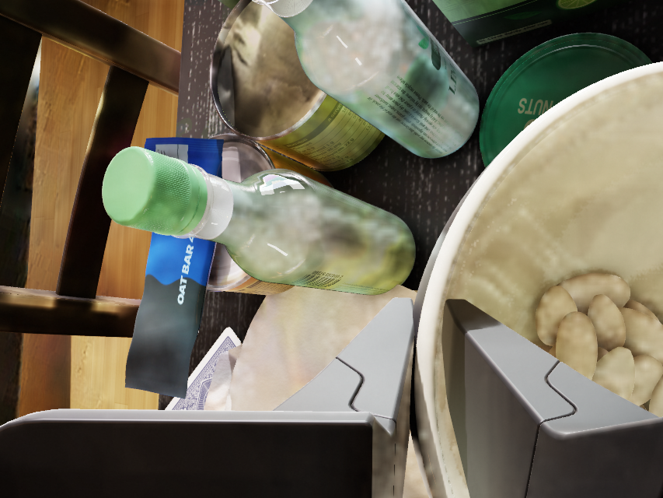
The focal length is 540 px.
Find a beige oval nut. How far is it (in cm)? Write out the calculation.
Location: (643, 340)
Opposite edges: (644, 354), (653, 318)
Span in the image = sqrt((653 - 644)**2 + (354 - 318)**2) = 37 px
Physical span ~ 1.0 cm
Distance = focal length * physical span / span in the image = 540 * 1.0 / 37 = 14.6 cm
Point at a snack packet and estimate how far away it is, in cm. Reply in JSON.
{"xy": [170, 349], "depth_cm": 28.9}
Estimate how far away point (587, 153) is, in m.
0.119
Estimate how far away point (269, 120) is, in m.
0.282
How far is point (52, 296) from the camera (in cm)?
69.7
